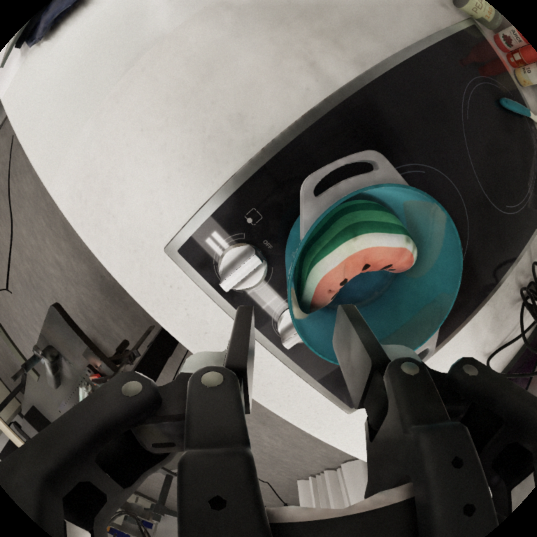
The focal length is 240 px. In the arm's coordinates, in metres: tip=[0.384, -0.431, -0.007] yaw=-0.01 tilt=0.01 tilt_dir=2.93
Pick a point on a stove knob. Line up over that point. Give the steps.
Stove knob: pixel (232, 268)
Going straight down, the gripper lands at: (291, 298)
Offset right in the image: about -0.042 m
Offset up in the image: about -0.006 m (as if seen from straight overhead; perspective puts the point's pixel above the landing spot)
Image right, in the arm's axes = (cos(yaw), sin(yaw)) = (cos(-0.01), sin(-0.01)) = (1.000, -0.010)
Image up, in the arm's axes = (-sin(yaw), cos(yaw)) = (0.010, 1.000)
Move = offset right * image right + offset up * image up = -0.042 * (1.000, -0.010) + (-0.006) * (0.010, 1.000) = (-0.042, -0.006) m
New position = tip + move = (0.384, -0.431) + (-0.042, -0.006) = (0.342, -0.437) m
Distance to move = sqrt((-0.042)^2 + (-0.006)^2) = 0.042 m
Already lined up (within 0.02 m)? 0.042 >= 0.02, so no
